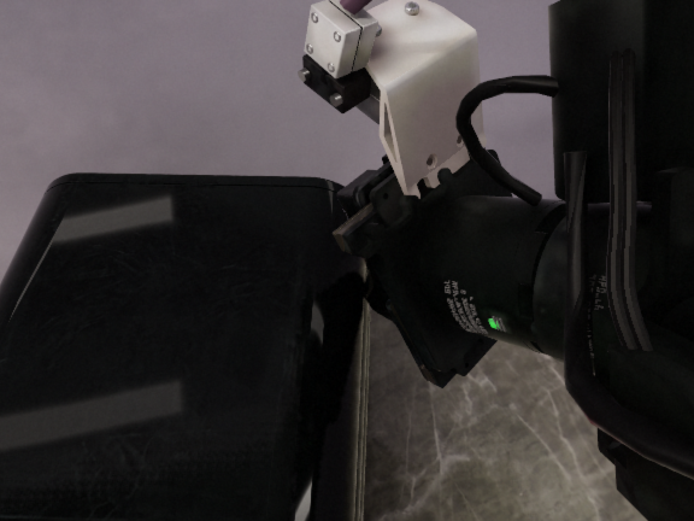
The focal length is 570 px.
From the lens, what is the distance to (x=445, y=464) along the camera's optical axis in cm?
41.4

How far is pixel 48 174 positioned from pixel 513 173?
0.363m

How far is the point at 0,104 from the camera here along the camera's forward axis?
356 mm

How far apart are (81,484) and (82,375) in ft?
0.160

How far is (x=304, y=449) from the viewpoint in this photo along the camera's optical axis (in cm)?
24.1

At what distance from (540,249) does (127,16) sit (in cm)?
26.9

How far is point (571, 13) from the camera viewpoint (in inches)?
5.87

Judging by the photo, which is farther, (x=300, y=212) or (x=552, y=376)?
(x=552, y=376)

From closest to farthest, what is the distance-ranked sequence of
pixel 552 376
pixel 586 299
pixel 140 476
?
pixel 586 299, pixel 140 476, pixel 552 376

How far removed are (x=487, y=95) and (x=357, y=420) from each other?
164 mm

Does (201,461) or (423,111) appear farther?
(201,461)

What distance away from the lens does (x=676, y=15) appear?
0.412ft

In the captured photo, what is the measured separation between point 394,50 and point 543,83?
6.1cm

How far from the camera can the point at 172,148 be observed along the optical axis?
40.4 centimetres

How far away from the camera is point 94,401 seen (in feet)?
0.837

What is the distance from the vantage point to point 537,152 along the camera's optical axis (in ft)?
1.571

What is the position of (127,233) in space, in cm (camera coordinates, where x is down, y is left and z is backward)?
(-1.4, 11.7, -31.0)

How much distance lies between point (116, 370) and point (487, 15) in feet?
0.995

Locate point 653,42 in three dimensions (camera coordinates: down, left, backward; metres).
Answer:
(-0.052, -0.074, -0.135)

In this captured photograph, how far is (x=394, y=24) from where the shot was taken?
210mm

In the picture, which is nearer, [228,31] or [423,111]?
[423,111]

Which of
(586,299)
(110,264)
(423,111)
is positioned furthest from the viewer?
(110,264)

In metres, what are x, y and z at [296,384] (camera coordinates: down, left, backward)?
(0.055, 0.022, -0.256)
